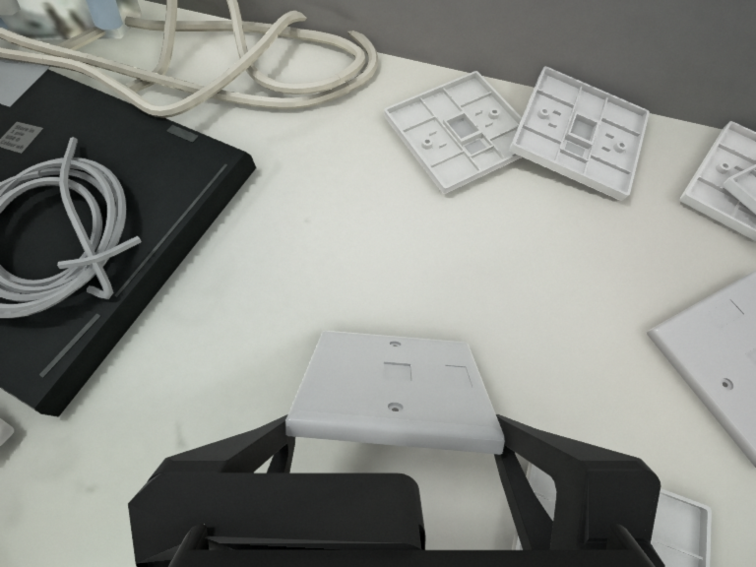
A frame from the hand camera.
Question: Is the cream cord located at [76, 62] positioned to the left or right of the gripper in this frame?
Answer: Left

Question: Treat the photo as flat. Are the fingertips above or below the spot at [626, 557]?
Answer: Above

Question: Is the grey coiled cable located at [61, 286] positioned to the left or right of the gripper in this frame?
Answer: Left

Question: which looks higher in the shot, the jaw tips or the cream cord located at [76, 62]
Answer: The cream cord located at [76, 62]

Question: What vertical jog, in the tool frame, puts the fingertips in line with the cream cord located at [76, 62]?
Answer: 20.2 cm up

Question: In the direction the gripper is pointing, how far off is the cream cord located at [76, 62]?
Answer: Approximately 18.8 cm

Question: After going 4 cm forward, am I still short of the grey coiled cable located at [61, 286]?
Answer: Yes

